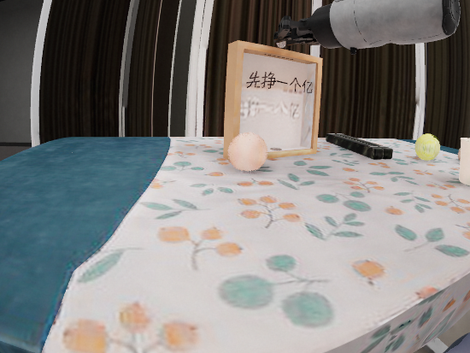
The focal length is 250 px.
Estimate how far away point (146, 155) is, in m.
0.473
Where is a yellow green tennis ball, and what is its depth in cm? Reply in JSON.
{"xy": [431, 148], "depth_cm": 53.2}
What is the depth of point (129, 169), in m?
0.366
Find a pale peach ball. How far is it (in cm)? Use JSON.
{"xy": [252, 152], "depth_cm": 39.0}
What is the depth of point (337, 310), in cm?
12.0
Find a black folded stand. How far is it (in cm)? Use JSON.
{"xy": [356, 145], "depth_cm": 61.4}
